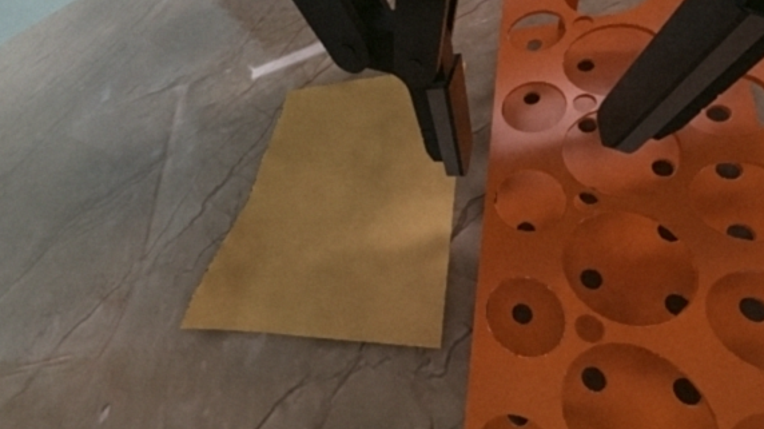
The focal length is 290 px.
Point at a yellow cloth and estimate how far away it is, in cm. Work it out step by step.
Position in the image: (362, 159)
Opposite edges: (311, 336), (331, 83)
Size in pixels = √((331 − 311)² + (336 − 83)²) = 254 px
Actual size ≈ 17.1 cm
Distance from the camera = focal length × actual size ÷ size in pixels = 290 × 17.1 ÷ 254 = 19.5 cm
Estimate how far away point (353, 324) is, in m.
0.150
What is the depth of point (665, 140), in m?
0.125
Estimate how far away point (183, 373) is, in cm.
17.6
